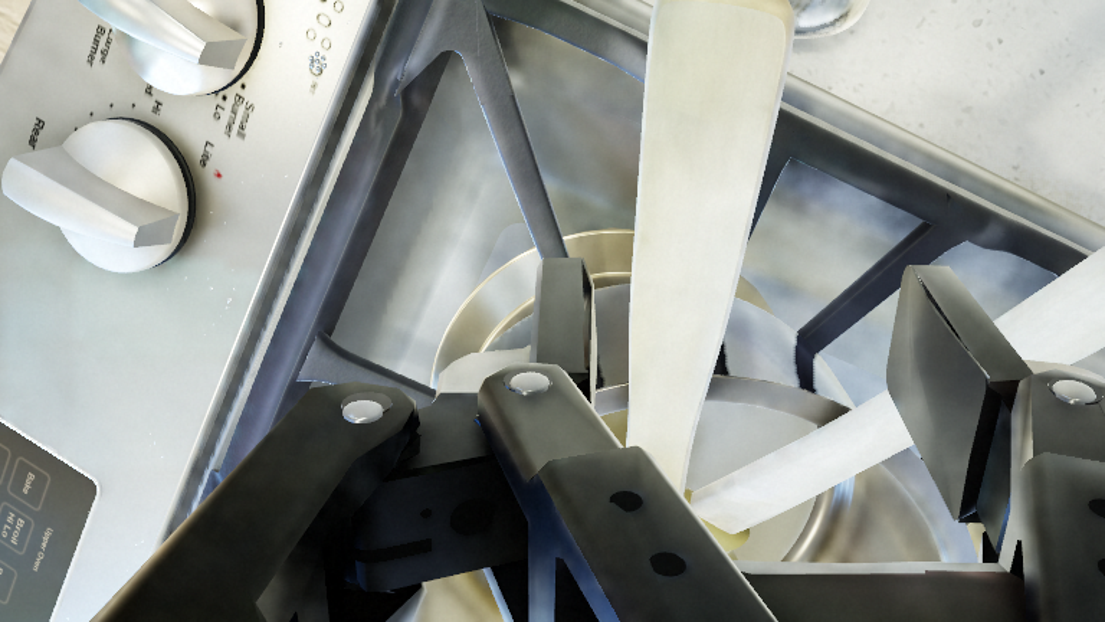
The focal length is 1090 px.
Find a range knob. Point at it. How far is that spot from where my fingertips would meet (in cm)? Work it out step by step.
Where the fingertips would meet: at (732, 308), depth ~ 17.4 cm
Range knob: at (125, 172), depth ~ 36.7 cm
Ahead = object depth - fingertip depth = 36.7 - 17.4 = 19.3 cm
Right of the fingertips ~ -17.2 cm
Down from the fingertips ~ -4.6 cm
Straight-line distance = sqrt(ahead**2 + right**2 + down**2) = sqrt(19.3**2 + (-17.2)**2 + (-4.6)**2) = 26.3 cm
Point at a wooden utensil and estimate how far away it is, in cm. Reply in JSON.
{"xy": [737, 97], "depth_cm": 19.6}
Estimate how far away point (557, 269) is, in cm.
16.1
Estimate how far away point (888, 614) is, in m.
0.10
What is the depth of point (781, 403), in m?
0.28
